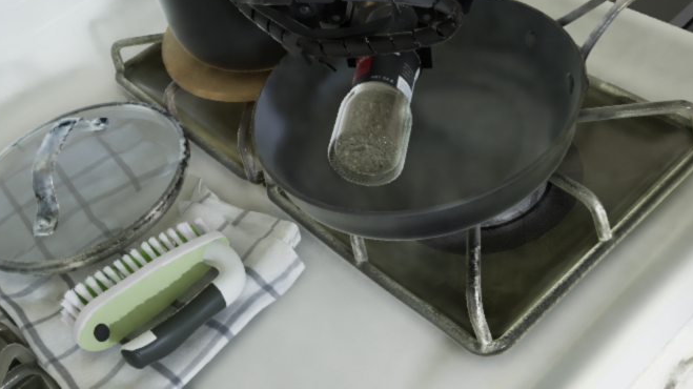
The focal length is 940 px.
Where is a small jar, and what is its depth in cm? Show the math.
Location: (357, 136)
Endpoints: (339, 107), (411, 122)
Size in the image = √((411 - 339)² + (122 - 107)²) = 74 px
Physical size ≈ 4.3 cm
Distance = focal length · physical size / size in the image = 940 · 4.3 / 74 = 54.6 cm
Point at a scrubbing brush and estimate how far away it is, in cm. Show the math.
Location: (156, 287)
Endpoints: (81, 347), (231, 247)
Size in the image = √((231 - 81)² + (347 - 247)²) = 180 px
Physical size ≈ 10.4 cm
Distance = focal length · physical size / size in the image = 940 · 10.4 / 180 = 54.3 cm
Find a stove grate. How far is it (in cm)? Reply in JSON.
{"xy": [650, 203], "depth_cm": 56.7}
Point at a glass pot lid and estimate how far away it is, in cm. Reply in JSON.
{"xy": [115, 159], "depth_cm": 67.6}
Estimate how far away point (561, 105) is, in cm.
58.5
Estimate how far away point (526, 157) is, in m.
0.57
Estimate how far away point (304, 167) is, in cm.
60.3
